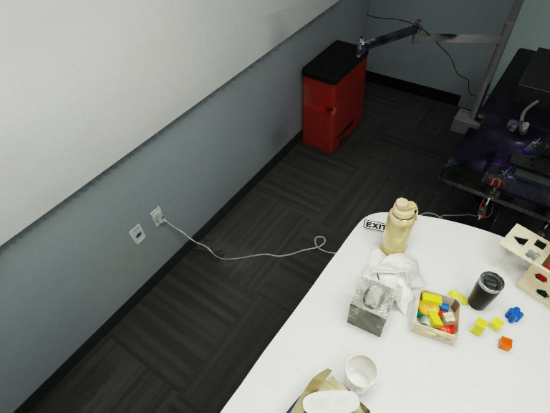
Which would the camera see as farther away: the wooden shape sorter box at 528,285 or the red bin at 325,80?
The red bin.
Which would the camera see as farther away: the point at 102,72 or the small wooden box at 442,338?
The point at 102,72.
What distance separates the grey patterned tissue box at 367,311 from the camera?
1.13 metres.
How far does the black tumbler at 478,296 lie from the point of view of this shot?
1.19 metres.
